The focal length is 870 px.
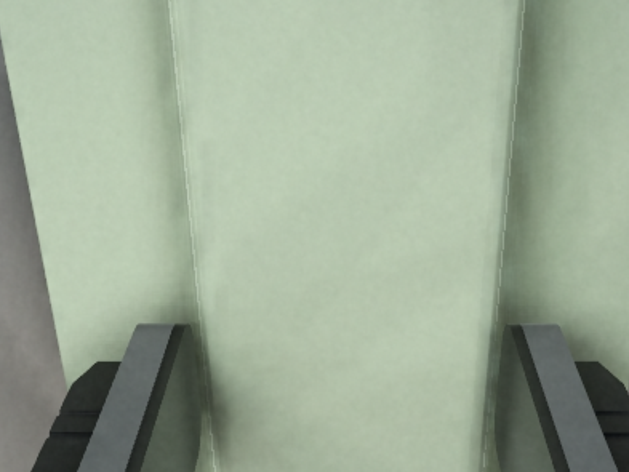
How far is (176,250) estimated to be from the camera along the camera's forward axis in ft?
0.383

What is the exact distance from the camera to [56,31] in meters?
0.104

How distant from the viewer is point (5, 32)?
0.104 meters

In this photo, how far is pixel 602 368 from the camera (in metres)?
0.112

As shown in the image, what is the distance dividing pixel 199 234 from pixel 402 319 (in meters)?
0.028

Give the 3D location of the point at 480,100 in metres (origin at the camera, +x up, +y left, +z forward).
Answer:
(0.015, -0.019, 0.097)

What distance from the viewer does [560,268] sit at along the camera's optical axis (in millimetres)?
116

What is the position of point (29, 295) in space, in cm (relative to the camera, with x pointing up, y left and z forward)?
(-1.0, 4.8, 14.9)

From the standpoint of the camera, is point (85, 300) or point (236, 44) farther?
point (85, 300)

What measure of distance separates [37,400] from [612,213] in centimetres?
10.6

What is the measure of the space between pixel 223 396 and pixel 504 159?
0.048 metres

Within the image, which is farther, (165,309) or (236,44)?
(165,309)

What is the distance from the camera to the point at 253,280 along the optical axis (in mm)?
108

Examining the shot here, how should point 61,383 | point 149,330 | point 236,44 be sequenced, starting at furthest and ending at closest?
point 61,383 → point 149,330 → point 236,44

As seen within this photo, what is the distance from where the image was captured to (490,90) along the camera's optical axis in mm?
97

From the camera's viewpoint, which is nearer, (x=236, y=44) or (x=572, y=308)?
(x=236, y=44)

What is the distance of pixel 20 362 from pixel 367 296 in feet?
0.250

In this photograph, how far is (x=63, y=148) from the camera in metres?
0.111

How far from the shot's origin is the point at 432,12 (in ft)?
0.305

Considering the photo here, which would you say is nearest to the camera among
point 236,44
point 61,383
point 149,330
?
point 236,44

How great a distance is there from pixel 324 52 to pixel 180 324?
0.142 ft

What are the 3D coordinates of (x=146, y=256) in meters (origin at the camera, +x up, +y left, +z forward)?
(-0.003, 0.022, 0.117)
